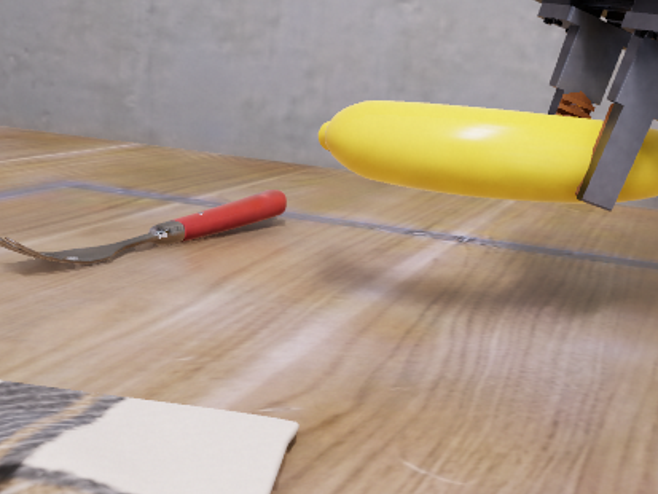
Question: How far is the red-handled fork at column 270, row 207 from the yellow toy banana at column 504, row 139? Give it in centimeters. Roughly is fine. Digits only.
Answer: 22

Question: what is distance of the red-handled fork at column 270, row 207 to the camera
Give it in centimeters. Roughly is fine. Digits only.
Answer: 56

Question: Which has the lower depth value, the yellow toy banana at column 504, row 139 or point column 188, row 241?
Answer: yellow toy banana at column 504, row 139

